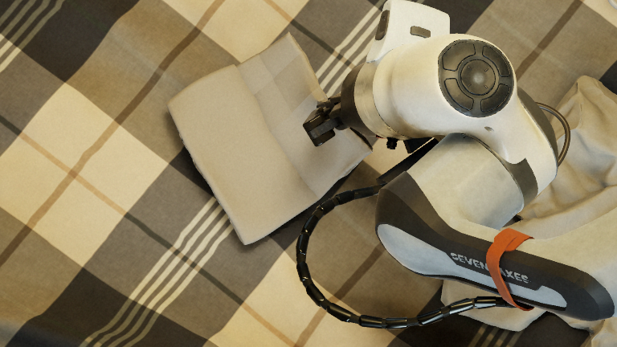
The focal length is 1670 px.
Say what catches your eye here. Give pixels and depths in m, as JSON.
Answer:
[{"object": "folded cloth square", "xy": [254, 123], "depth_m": 1.823}]

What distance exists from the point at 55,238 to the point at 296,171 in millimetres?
269

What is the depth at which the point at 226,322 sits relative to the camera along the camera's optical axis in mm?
1806

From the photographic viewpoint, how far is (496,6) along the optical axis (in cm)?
193.6

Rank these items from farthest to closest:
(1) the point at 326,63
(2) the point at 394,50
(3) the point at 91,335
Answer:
(1) the point at 326,63 > (3) the point at 91,335 > (2) the point at 394,50

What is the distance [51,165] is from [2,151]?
2.14 inches

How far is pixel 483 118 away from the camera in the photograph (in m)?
1.432

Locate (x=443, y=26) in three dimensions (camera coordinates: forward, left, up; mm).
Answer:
(1588, -129, 139)

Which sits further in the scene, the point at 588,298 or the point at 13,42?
the point at 13,42

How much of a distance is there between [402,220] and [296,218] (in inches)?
15.86

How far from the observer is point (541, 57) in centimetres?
192.9

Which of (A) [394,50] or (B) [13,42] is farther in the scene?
(B) [13,42]

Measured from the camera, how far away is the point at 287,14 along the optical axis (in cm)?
190.5

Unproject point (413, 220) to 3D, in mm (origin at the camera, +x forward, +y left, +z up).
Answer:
(1446, -91, -41)

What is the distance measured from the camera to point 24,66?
5.999 feet

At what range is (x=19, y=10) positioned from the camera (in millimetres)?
1841

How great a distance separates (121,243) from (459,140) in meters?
0.481

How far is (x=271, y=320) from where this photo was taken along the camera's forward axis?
1819 mm
